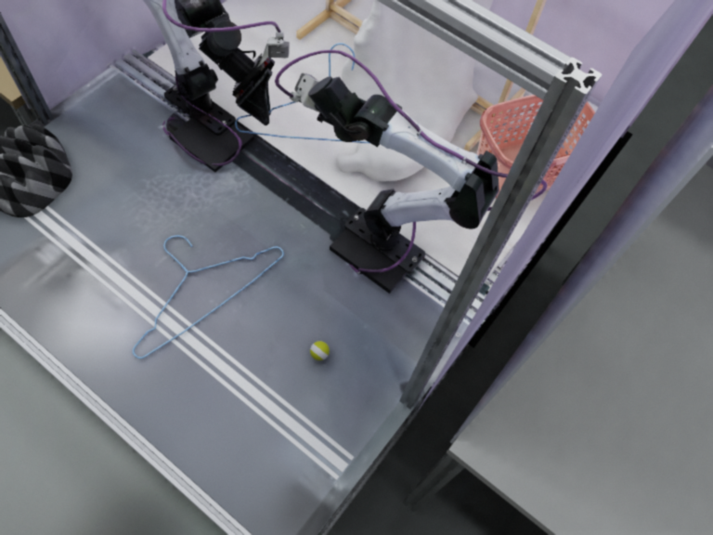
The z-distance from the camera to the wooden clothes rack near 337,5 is 1.88 m.
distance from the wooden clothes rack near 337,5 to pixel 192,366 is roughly 1.14 m
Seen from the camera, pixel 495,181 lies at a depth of 1.22 m.
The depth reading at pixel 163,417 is 1.32 m.
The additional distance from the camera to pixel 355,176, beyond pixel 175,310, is 0.22 m.
